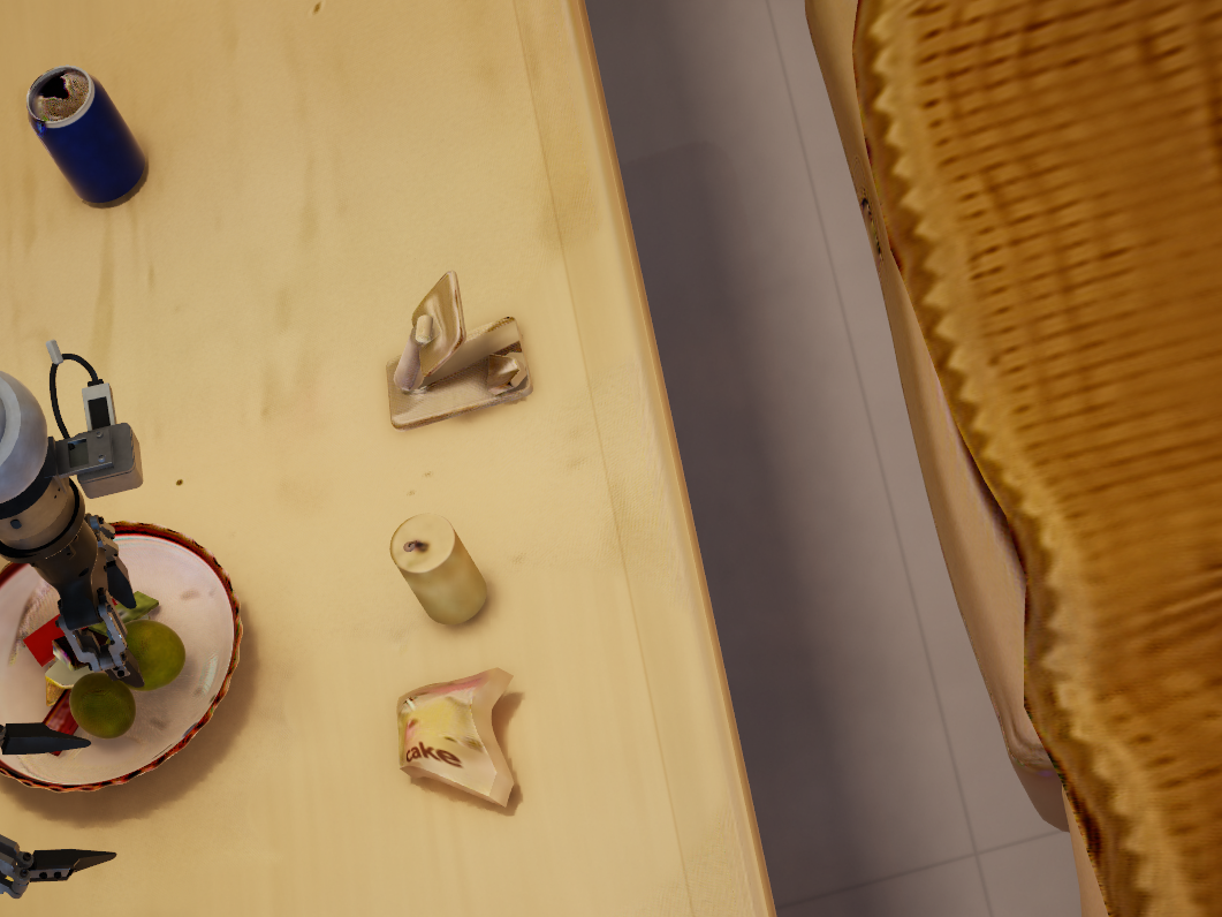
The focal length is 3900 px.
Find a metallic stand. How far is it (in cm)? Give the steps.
Position in the image: (464, 365)
Opposite edges: (387, 362), (518, 324)
Apparent size = sqrt((518 - 387)^2 + (362 - 324)^2) = 136 px
Physical size: about 10.7 cm
Distance from the camera = focal length * physical size / apparent size = 3900 * 10.7 / 136 = 306.8 cm
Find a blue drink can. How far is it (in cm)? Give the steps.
Position in the image: (88, 145)
Opposite edges: (44, 72), (125, 194)
Apparent size = sqrt((125 - 44)^2 + (194 - 72)^2) = 146 px
Physical size: about 12.2 cm
Distance from the camera = focal length * physical size / apparent size = 3900 * 12.2 / 146 = 325.9 cm
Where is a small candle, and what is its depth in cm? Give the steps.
Position in the image: (433, 545)
Opposite edges: (410, 586), (467, 551)
Apparent size = sqrt((467 - 410)^2 + (586 - 551)^2) = 67 px
Physical size: about 4.9 cm
Distance from the camera = focal length * physical size / apparent size = 3900 * 4.9 / 67 = 285.2 cm
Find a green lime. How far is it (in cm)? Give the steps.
Position in the image: (100, 704)
Opposite edges: (71, 690), (133, 721)
Apparent size = sqrt((133 - 71)^2 + (721 - 690)^2) = 69 px
Physical size: about 5.2 cm
Distance from the camera = focal length * physical size / apparent size = 3900 * 5.2 / 69 = 293.9 cm
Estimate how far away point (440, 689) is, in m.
2.835
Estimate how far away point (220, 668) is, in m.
2.904
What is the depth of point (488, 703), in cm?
282.0
